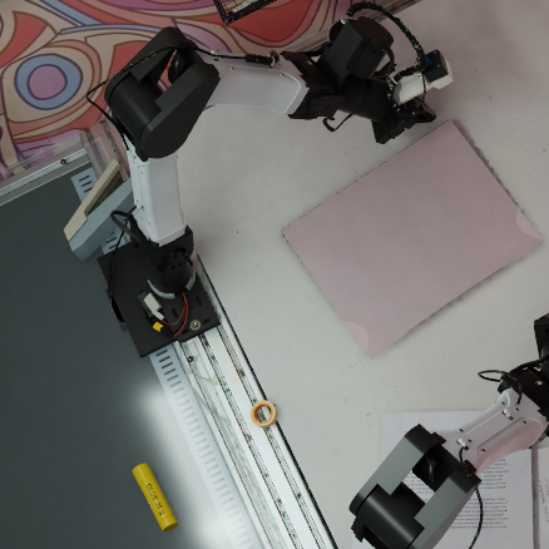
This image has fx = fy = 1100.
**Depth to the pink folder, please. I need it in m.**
1.62 m.

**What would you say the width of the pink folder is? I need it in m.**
0.31 m.

